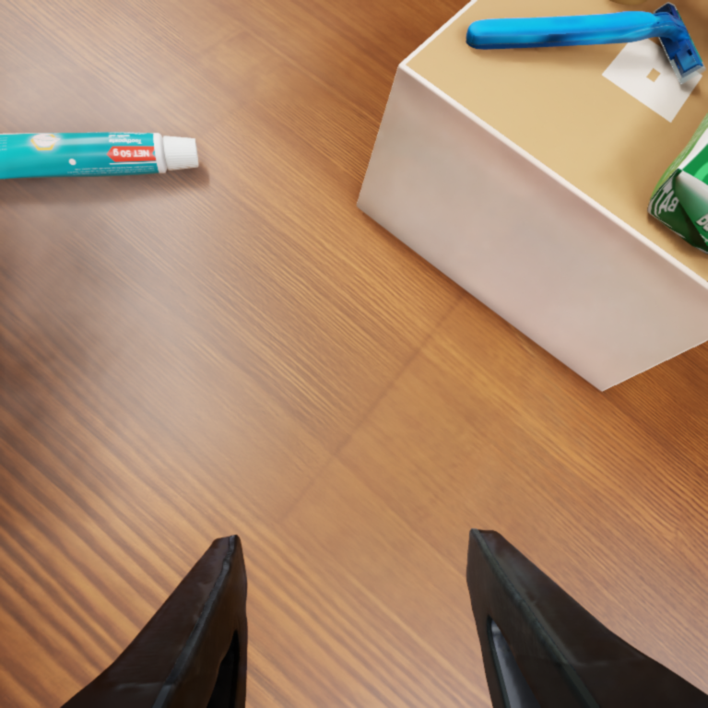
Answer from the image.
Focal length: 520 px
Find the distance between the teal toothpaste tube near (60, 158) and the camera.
Roughly 27.3 cm

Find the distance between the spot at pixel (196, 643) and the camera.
Roughly 6.1 cm

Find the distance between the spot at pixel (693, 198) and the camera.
Roughly 19.7 cm

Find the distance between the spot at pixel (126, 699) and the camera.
Roughly 5.2 cm

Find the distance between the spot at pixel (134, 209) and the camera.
Roughly 29.1 cm

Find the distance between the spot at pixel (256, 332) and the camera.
Roughly 27.9 cm

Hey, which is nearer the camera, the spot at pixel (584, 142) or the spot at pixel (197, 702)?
The spot at pixel (197, 702)

